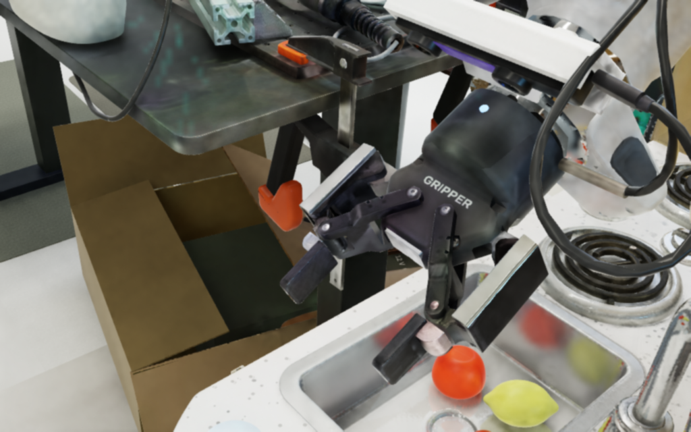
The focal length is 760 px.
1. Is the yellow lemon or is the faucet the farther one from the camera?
yellow lemon
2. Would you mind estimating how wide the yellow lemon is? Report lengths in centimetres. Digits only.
4.3
